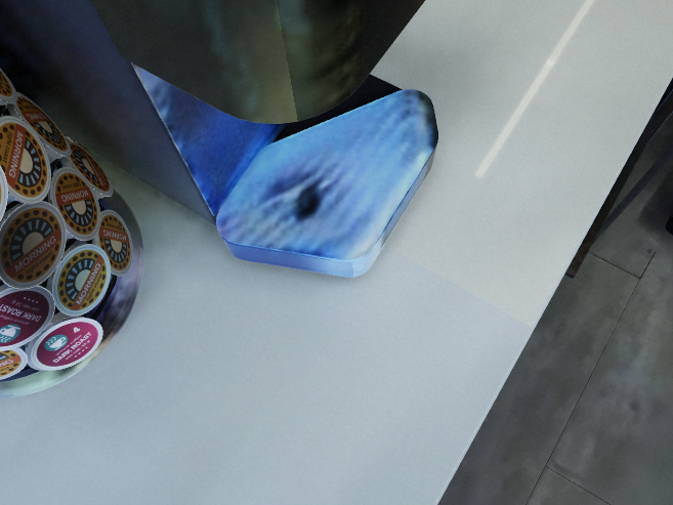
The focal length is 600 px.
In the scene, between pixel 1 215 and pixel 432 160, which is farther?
pixel 432 160

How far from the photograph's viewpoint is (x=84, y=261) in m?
0.41

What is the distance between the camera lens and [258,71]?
0.26 metres

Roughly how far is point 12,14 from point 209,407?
294 mm

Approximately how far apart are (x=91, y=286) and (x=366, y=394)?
0.21m

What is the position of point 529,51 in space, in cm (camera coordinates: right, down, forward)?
(17.7, -18.5, 56.2)

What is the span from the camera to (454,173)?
0.52 meters

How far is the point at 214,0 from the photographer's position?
220 mm

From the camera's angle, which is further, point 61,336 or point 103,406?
point 103,406

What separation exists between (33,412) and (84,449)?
5.3 centimetres

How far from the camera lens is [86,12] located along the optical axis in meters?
0.29

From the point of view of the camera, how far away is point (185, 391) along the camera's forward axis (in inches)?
18.16

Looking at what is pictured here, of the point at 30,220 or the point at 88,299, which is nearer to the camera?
the point at 30,220

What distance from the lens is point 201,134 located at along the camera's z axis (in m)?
0.40

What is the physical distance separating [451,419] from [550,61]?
33.5cm

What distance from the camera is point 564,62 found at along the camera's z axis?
1.822ft

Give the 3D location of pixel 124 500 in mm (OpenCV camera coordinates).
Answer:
(-154, 180, 434)

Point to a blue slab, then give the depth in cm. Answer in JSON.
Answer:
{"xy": [340, 178], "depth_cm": 47.7}
